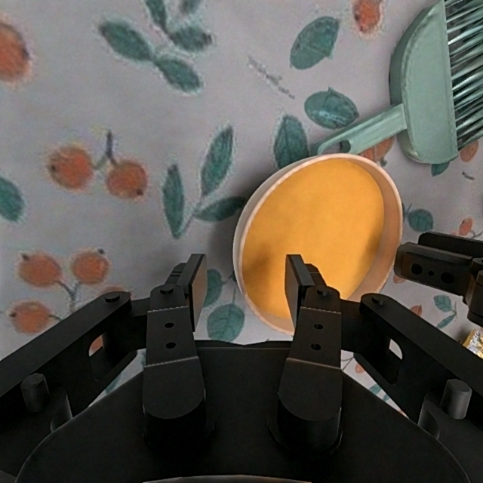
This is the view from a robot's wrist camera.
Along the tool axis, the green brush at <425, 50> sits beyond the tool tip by 11.6 cm.
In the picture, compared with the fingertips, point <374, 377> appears lower.
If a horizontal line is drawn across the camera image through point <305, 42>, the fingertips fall below it.
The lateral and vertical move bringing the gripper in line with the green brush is 12.7 cm to the right and 12.3 cm up.
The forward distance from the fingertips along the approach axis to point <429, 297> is 15.9 cm.
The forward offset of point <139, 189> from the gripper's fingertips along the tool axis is 5.0 cm.
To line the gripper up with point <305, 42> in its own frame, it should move 3.8 cm to the right and 12.3 cm up.
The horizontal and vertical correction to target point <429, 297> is 19.7 cm to the right and 10.0 cm down.
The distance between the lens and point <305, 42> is 20.2 cm.
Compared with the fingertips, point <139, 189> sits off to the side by 6.7 cm to the left.
